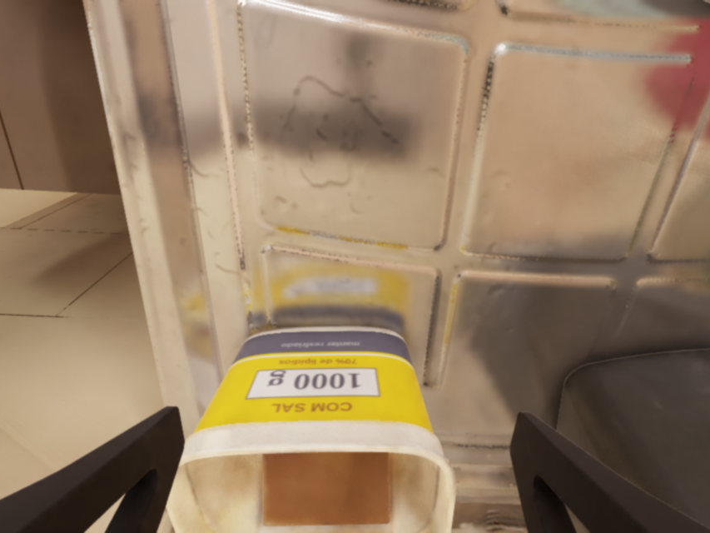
how far away is the surface at (x=510, y=281) from the camera in this shot
Options: 13.3 cm | 28.6 cm | 61.5 cm
28.6 cm
Compared with the surface at (x=436, y=427), is the surface at (x=615, y=44) closer to the camera?
Options: No | Yes
Yes
Let me know the depth of the surface at (x=426, y=183).
Options: 25.8 cm | 64.3 cm | 101.6 cm | 40.7 cm
25.8 cm
